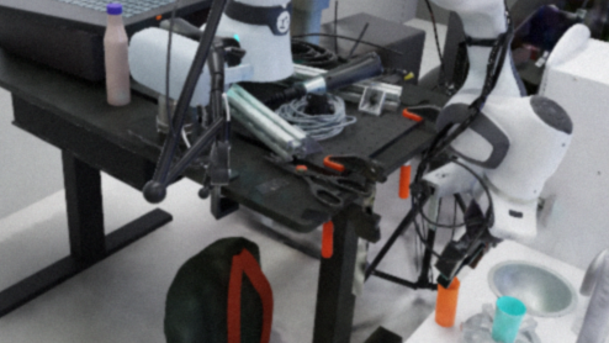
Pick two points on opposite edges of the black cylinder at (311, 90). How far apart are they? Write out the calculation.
Physical size ~ 22.5 cm
Edge pixels: (272, 106), (380, 62)
Size in pixels = sqrt((380 - 272)**2 + (106 - 62)**2) = 117 px
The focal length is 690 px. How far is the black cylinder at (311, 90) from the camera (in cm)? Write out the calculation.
Distance from the camera = focal length * physical size / size in pixels = 690 * 22.5 / 117 = 132.7 cm
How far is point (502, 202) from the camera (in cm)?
99.2
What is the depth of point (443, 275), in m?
1.099
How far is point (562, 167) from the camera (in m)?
1.324
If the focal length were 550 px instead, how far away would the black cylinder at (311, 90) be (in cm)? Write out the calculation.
Distance from the camera = focal length * physical size / size in pixels = 550 * 22.5 / 117 = 105.8 cm
